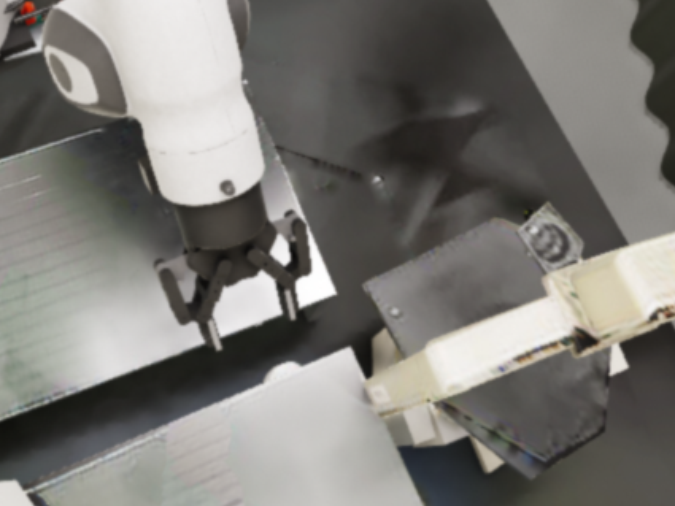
Does the camera see the spot at (513, 238) at a greater distance than the beige microscope at pixel (526, 318)?
1: Yes 2: No
1

Compare the spot at (258, 240) with the spot at (461, 15): which one is closer to the camera?
1: the spot at (258, 240) 2: the spot at (461, 15)
1

For the spot at (145, 202) and the spot at (378, 248), whose distance to the camera is larger?
1: the spot at (378, 248) 2: the spot at (145, 202)
1

Estimate how far from the lens the spot at (583, 473) is.
1: 28 cm 2: 53 cm 3: 101 cm
3

Give me the range from the camera to the spot at (512, 195).
1: 58 cm 2: 109 cm 3: 204 cm 4: 382 cm
2

How far are the beige microscope at pixel (526, 318) and the spot at (512, 195) from each other?
1: 47 cm 2: 67 cm
1

